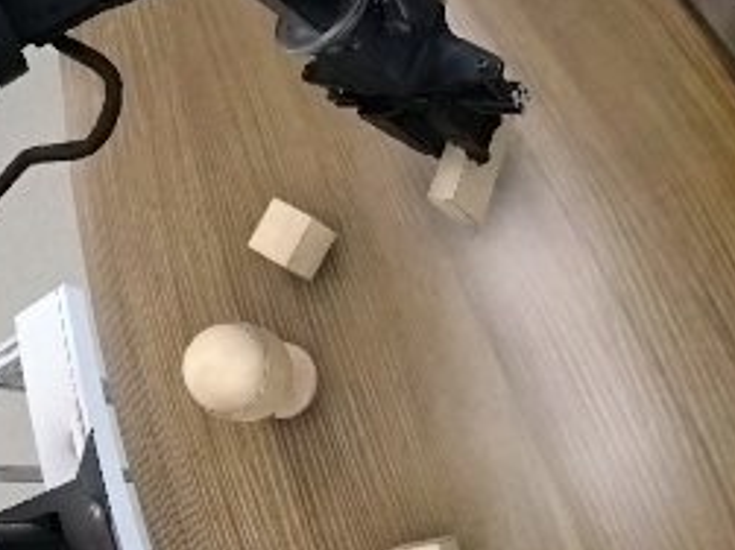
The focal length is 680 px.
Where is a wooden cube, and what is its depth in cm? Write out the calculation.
Location: (291, 229)
Endpoints: (261, 221), (324, 256)
Size in the image = √((324 - 261)² + (256 - 221)²) = 72 px
True size ≈ 4.0 cm
Distance from the camera = focal length · true size / size in the image = 680 · 4.0 / 72 = 37.8 cm
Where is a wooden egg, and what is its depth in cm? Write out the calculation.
Location: (221, 358)
Endpoints: (224, 324), (224, 411)
Size in the image = 411 - 324 = 87 px
True size ≈ 4.0 cm
Distance from the camera = focal length · true size / size in the image = 680 · 4.0 / 87 = 31.3 cm
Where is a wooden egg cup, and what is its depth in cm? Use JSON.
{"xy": [279, 358], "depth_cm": 31.3}
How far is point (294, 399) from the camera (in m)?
0.350
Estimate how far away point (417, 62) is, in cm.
25.3
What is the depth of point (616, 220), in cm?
31.9
